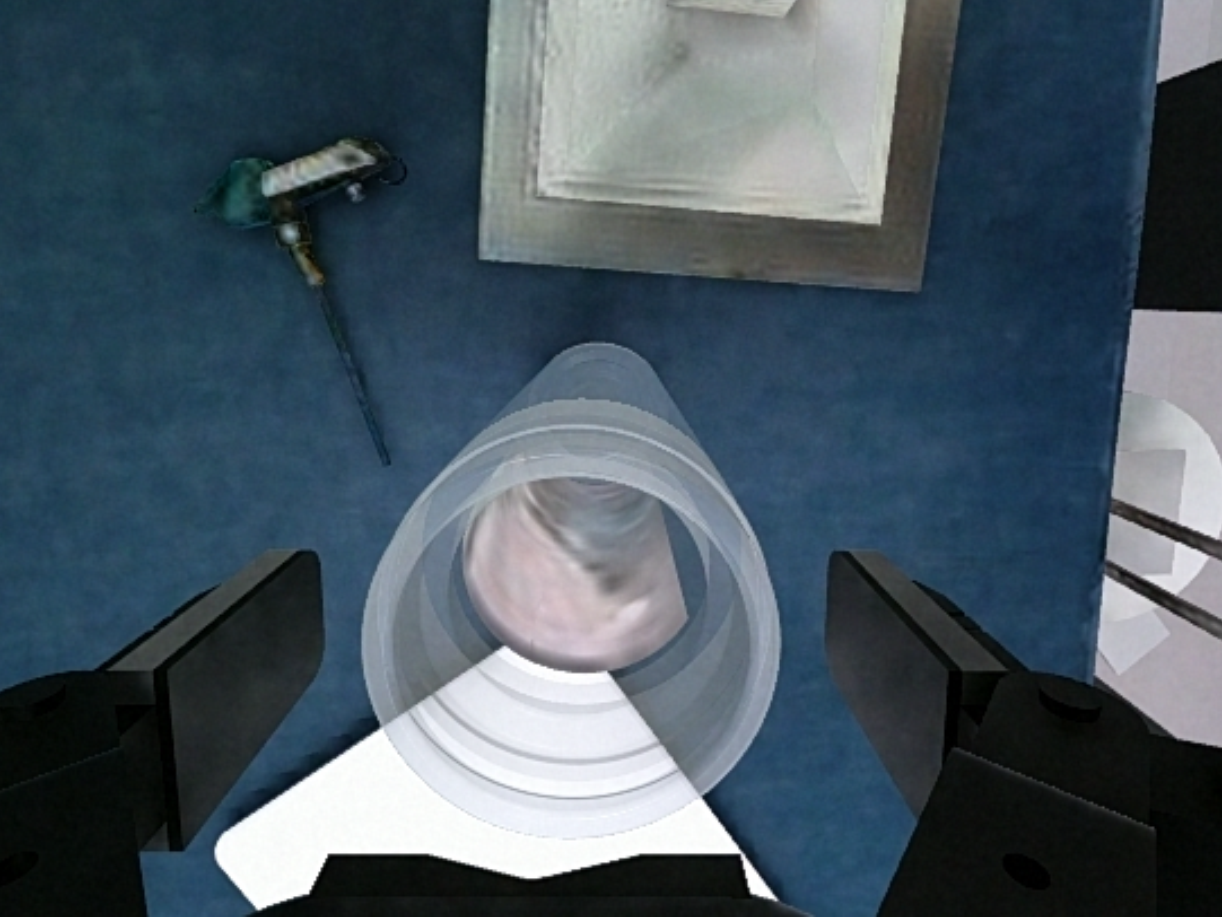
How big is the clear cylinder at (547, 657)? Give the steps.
Real size: about 6.4 cm
Endpoints: (424, 781), (724, 481)
Size in pixels = sqrt((724 - 424)^2 + (781 - 481)^2) = 424 px
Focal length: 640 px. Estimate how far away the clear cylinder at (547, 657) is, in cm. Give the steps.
Distance = focal length * real size / size in pixels = 640 * 6.4 / 424 = 9.7 cm
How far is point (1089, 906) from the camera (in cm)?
3.6
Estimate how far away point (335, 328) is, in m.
0.27
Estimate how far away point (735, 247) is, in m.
0.28
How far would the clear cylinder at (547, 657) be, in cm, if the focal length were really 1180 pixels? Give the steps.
Distance = focal length * real size / size in pixels = 1180 * 6.4 / 424 = 17.8 cm
